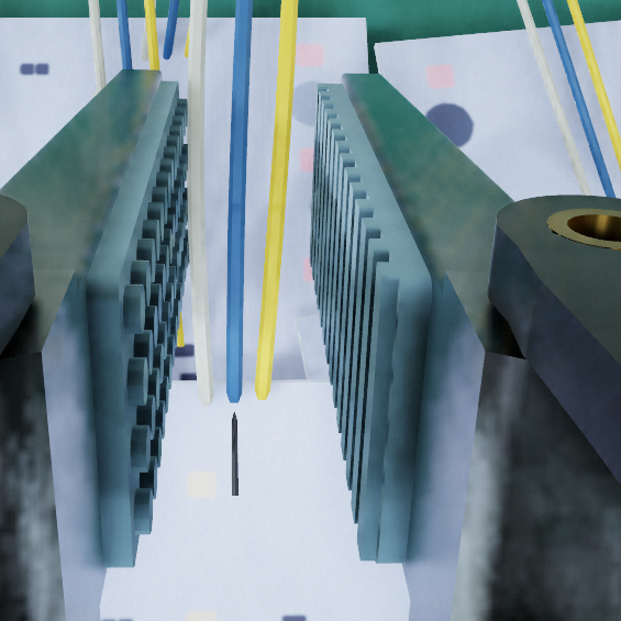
**Could you check which is nearer to the camera, point (292, 146) or point (147, 332)? Tell me briefly.**
Point (147, 332) is in front.

**Quick one: point (99, 485) nearer the lens than point (296, 501)? True or false?**
true

**Estimate how far from the lens the cable at (597, 76) is. Report lengths in centimetres. Tell me briefly.**
13.2 centimetres or so.

**What's the straight distance from point (292, 146) over to the cable at (597, 76) (centimetres)? Tell me briefly.**
4.2 centimetres

